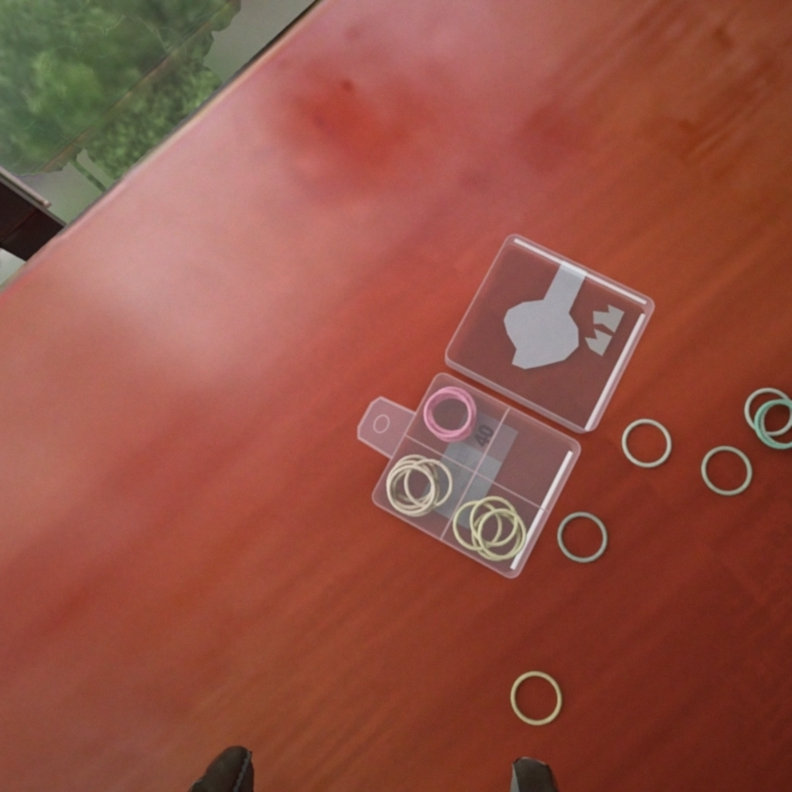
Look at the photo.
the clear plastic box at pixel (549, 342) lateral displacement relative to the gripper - right 63 mm
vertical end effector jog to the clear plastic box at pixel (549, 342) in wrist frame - up 14 mm
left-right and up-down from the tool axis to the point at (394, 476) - left 4 mm; down 34 mm
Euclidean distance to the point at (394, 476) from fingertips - 157 mm
